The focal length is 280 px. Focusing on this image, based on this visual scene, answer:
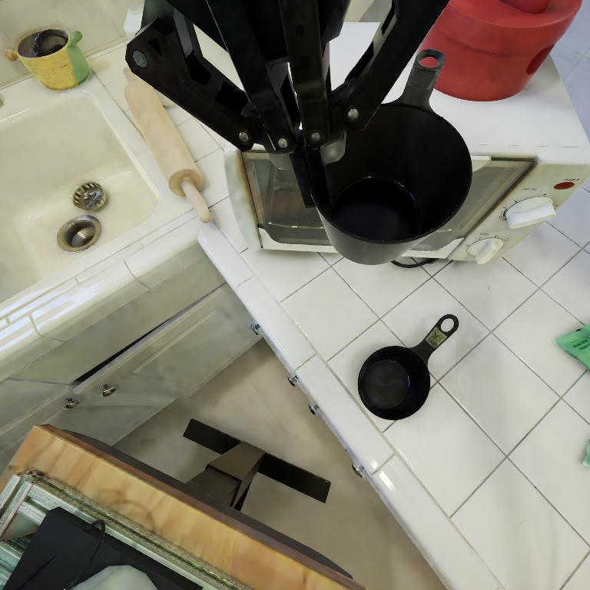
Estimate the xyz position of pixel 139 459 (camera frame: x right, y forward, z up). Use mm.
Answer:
(-653, 1159, -688)

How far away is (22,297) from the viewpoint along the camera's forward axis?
1.435ft

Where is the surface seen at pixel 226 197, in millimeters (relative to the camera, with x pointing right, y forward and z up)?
(-125, 502, 178)

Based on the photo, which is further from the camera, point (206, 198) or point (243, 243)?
point (206, 198)

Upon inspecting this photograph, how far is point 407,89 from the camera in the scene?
0.17 m

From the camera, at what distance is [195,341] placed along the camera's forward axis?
2.582ft

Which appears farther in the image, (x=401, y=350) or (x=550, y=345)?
(x=550, y=345)

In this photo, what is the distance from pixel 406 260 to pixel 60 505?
63.9cm

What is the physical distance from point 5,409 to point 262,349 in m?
0.89

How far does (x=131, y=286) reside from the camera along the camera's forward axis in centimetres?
46.1

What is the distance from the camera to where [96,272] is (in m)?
0.45

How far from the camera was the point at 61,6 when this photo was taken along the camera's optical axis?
1.945 feet

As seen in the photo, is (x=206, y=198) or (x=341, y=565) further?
(x=341, y=565)

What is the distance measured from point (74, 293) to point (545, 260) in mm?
746

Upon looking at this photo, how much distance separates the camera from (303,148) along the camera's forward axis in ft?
0.46

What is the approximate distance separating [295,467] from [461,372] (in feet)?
3.16

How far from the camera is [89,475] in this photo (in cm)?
45.1
